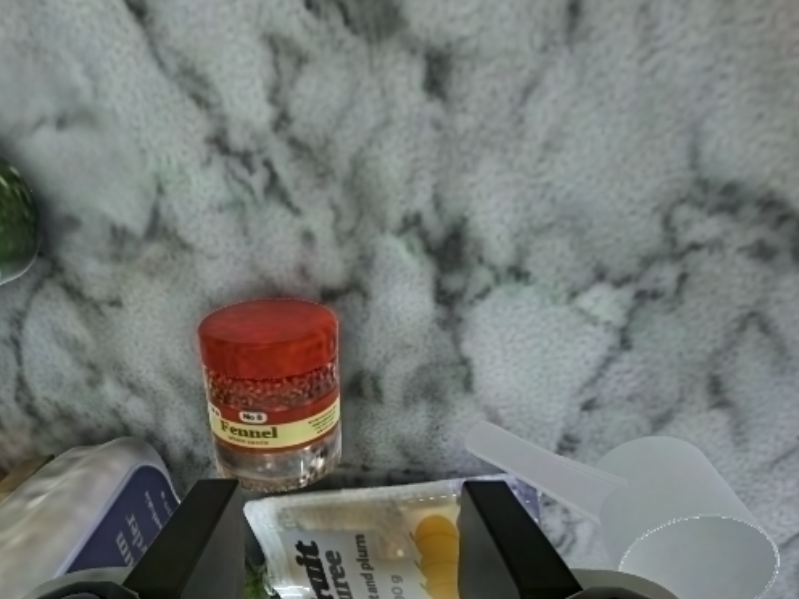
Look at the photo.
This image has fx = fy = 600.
- Say whether pixel (295, 292) is less than 90 mm from the pincer tips. Reply YES or NO.
- NO
- In the image, to point at pixel (113, 65), up or down for the end effector?
- Up
- Which side would I find the small jar near (274, 429) on relative to my fingers, left or right?
- Left
